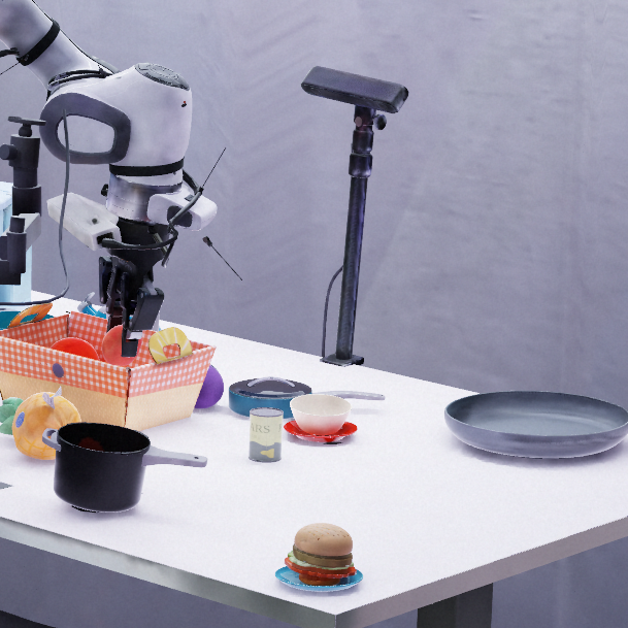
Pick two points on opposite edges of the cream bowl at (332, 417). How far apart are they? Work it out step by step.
Physical span ~ 7.3 cm
Opposite edges: (293, 414), (348, 414)
Span in the image = 348 - 293 = 55 px
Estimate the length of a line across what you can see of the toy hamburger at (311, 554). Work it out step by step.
Physical span ~ 7.4 cm
Opposite edges: (287, 554), (352, 554)
Span in the image = 352 - 287 = 65 px
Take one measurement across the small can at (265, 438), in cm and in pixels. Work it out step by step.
Physical span ~ 7.3 cm
Opposite edges: (265, 462), (266, 407)
Span in the image = sqrt((266 - 265)**2 + (462 - 407)**2) = 55 px
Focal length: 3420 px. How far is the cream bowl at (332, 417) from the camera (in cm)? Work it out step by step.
Depth = focal length * physical span / span in the image = 3420 * 7.3 / 55 = 453.9 cm
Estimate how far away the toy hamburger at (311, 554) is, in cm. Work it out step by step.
Depth = focal length * physical span / span in the image = 3420 * 7.4 / 65 = 389.4 cm
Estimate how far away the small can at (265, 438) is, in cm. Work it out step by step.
Depth = focal length * physical span / span in the image = 3420 * 7.3 / 55 = 453.9 cm
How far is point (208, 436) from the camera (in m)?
4.489
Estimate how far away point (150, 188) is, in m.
4.084
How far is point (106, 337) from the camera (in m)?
4.180
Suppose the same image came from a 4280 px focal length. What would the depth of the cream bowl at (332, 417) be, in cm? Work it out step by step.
Depth = focal length * physical span / span in the image = 4280 * 7.3 / 55 = 568.1 cm
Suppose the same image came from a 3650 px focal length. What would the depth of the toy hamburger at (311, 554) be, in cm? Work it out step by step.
Depth = focal length * physical span / span in the image = 3650 * 7.4 / 65 = 415.5 cm
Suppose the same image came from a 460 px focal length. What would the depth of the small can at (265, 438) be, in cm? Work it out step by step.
Depth = focal length * physical span / span in the image = 460 * 7.3 / 55 = 61.1 cm
